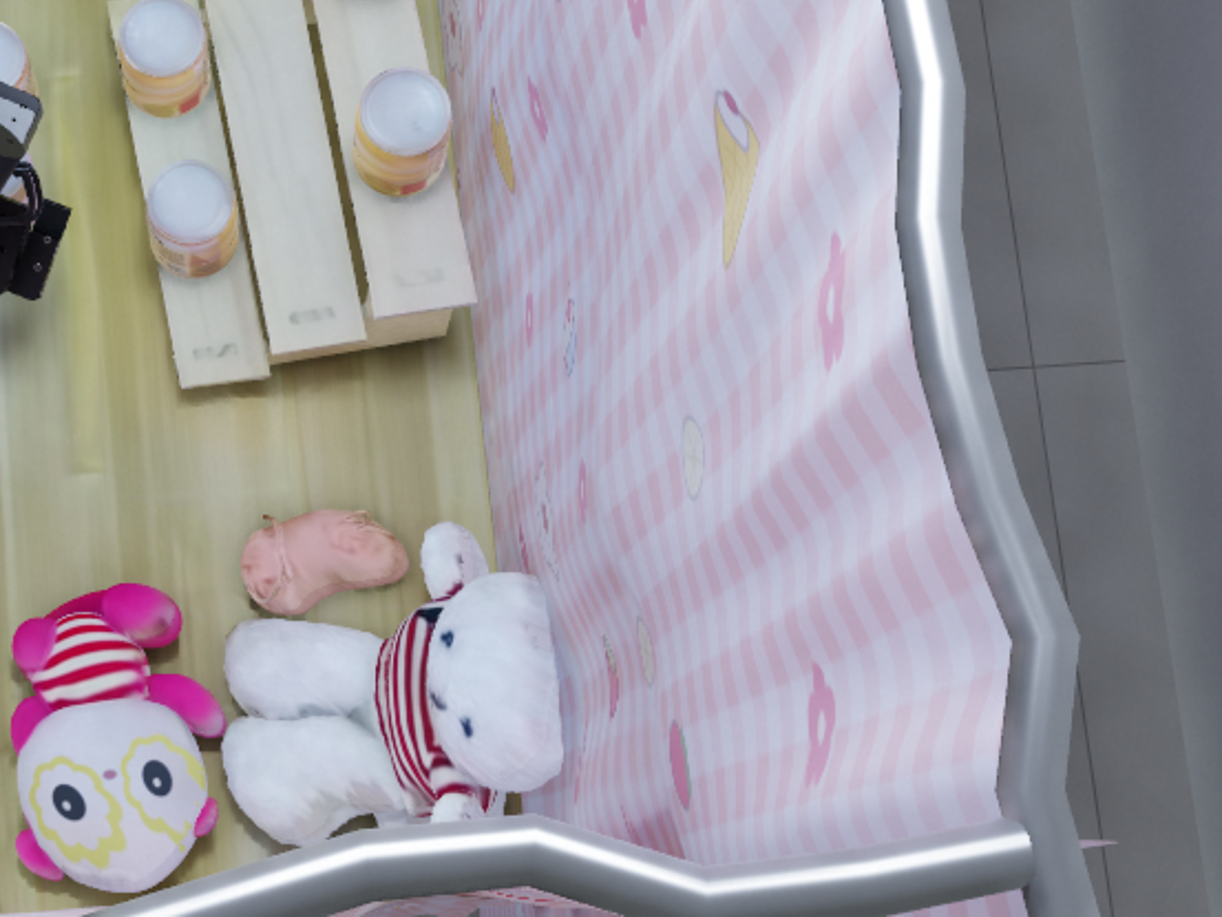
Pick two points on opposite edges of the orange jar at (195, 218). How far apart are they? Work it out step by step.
True size ≈ 6.3 cm
Endpoints: (145, 218), (236, 218)
Size in the image = 236 − 145 = 91 px
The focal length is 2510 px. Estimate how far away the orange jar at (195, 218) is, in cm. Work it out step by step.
Distance = focal length × true size / size in the image = 2510 × 6.3 / 91 = 173.8 cm
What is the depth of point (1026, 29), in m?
2.73
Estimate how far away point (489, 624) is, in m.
1.63
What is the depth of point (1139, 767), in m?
2.54
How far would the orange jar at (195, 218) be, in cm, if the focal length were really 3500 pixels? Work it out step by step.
Distance = focal length × true size / size in the image = 3500 × 6.3 / 91 = 242.3 cm
